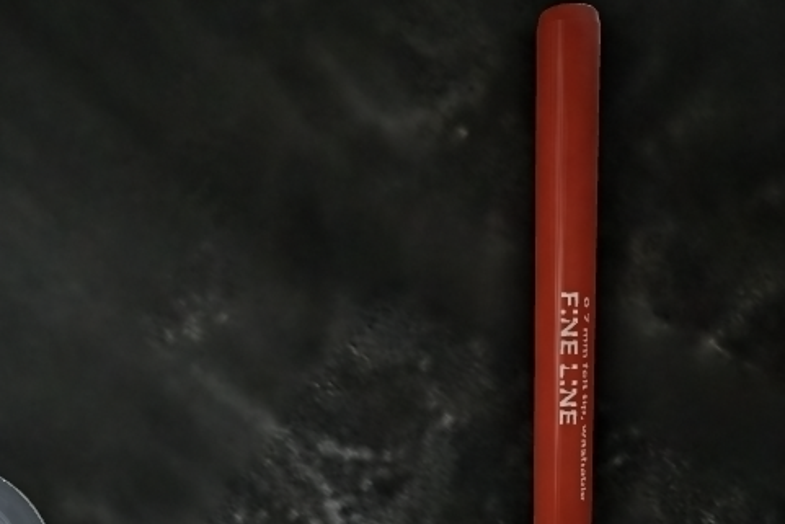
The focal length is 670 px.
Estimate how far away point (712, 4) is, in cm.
13.5
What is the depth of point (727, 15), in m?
0.136
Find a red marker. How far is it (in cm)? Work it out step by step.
Location: (576, 93)
Edge pixels: (535, 363), (593, 364)
Apparent size = √((593 - 535)² + (364 - 363)²) = 58 px
Actual size ≈ 1.1 cm
Distance = focal length · actual size / apparent size = 670 · 1.1 / 58 = 12.7 cm
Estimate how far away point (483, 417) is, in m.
0.145
